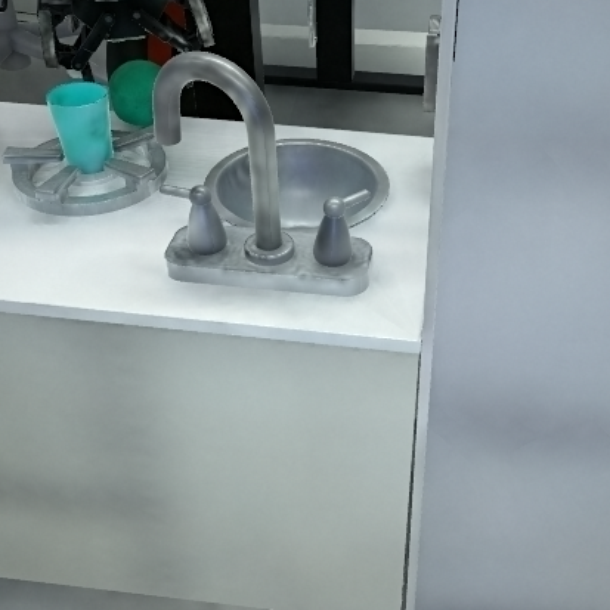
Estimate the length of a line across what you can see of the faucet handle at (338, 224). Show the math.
True span ≈ 5.5 cm
Endpoints: (327, 265), (347, 196)
Span in pixels = √((347 - 327)² + (265 - 196)²) = 72 px
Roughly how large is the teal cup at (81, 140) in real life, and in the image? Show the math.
True span ≈ 8.0 cm
Endpoints: (75, 83), (86, 174)
Span in pixels = √((86 - 75)² + (174 - 83)²) = 92 px
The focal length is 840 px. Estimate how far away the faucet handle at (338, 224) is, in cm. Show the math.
Depth = focal length · true span / span in pixels = 840 · 5.5 / 72 = 64.2 cm
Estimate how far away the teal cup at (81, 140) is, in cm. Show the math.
Depth = focal length · true span / span in pixels = 840 · 8.0 / 92 = 73.0 cm
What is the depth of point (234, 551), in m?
0.783
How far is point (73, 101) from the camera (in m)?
0.731
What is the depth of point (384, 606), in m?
0.811
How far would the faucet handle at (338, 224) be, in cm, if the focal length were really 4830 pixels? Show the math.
Depth = focal length · true span / span in pixels = 4830 · 5.5 / 72 = 369.0 cm
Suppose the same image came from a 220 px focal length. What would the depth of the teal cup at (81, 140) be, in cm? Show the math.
Depth = focal length · true span / span in pixels = 220 · 8.0 / 92 = 19.1 cm
